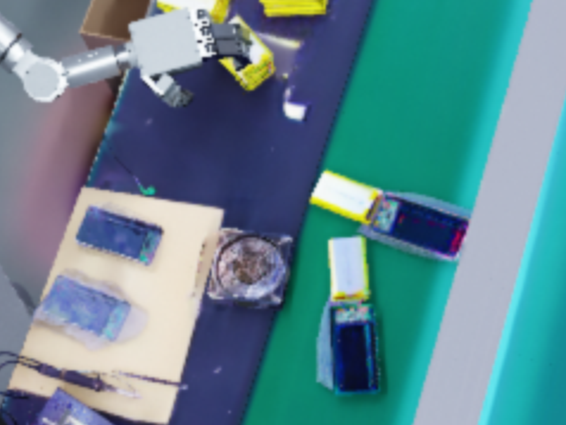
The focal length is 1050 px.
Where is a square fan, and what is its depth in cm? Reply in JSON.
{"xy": [260, 267], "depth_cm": 181.1}
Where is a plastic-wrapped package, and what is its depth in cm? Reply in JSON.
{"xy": [103, 314], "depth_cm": 186.4}
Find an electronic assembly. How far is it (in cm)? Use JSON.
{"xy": [360, 366], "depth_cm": 174.7}
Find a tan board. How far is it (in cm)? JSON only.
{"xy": [167, 340], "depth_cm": 184.3}
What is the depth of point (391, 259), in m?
1.801
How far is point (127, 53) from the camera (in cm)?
171.8
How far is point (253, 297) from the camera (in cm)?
180.6
